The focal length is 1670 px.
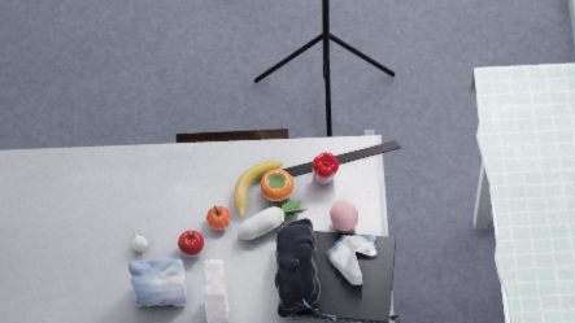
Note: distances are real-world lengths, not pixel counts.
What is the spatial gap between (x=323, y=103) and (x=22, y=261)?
4.589ft

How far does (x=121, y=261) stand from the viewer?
4138 millimetres

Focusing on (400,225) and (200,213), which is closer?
(200,213)

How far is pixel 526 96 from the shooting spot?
433.3 centimetres

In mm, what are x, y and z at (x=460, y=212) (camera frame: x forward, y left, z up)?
(5018, -520, -153)

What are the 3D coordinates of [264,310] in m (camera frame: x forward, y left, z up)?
(4.058, 0.057, -0.363)

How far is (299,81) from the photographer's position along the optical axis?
207.72 inches

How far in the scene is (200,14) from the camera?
5.417m

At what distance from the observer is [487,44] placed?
5.330 meters

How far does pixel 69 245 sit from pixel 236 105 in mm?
1200

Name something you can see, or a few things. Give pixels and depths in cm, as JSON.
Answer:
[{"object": "blue packet", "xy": [155, 280], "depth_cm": 398.1}, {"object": "toy radish", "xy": [255, 226], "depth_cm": 412.2}, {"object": "dark grey strip", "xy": [386, 148], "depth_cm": 428.2}, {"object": "white bag", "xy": [216, 274], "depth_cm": 391.4}, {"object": "toy banana", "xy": [271, 165], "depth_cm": 423.2}]

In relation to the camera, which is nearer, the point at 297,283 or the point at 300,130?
the point at 297,283

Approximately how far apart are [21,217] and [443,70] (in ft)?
5.377

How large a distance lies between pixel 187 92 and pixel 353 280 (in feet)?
4.610

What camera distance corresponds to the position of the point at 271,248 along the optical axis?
414.6 centimetres

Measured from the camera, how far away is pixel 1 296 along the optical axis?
4097mm

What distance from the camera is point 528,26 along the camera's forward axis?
536.3 cm

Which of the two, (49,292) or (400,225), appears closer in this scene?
(49,292)
